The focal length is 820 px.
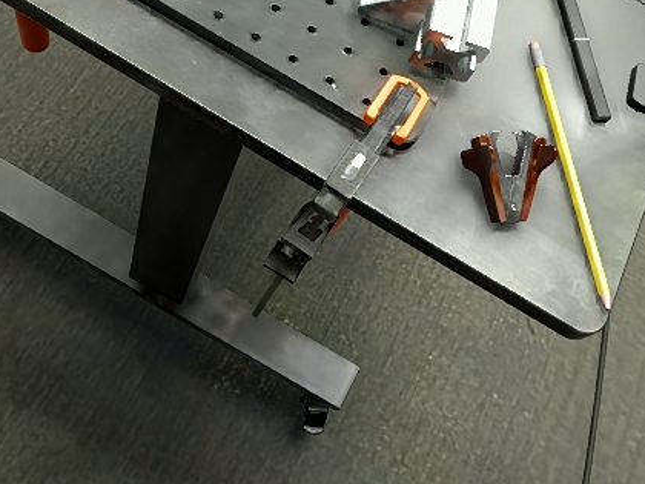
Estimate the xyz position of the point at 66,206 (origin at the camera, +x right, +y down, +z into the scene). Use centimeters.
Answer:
(-34.8, -4.8, 112.5)

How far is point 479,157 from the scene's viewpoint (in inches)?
19.18

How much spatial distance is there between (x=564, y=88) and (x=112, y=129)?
87.9 centimetres

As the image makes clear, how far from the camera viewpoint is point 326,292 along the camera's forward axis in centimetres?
127.4

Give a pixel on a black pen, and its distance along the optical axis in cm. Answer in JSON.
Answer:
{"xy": [585, 65], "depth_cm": 54.6}

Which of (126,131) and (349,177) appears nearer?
(349,177)

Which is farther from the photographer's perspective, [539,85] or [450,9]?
[539,85]

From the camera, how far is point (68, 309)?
116.7cm

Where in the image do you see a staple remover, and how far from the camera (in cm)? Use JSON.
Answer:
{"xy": [510, 208], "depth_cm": 48.7}

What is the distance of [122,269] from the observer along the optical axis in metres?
1.11

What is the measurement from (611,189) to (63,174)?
910mm

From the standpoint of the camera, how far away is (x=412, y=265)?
4.356 feet

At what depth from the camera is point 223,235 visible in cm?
126.2

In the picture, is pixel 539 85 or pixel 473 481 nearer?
pixel 539 85

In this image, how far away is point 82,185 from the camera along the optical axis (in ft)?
4.04

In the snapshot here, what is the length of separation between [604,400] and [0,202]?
0.96 metres

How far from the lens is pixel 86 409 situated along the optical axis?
3.706 ft

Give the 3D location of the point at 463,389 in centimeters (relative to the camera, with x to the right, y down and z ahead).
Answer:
(21.7, 22.7, 127.8)

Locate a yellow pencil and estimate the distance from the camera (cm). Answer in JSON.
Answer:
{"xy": [570, 182], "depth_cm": 51.5}

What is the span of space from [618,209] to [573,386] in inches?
34.22
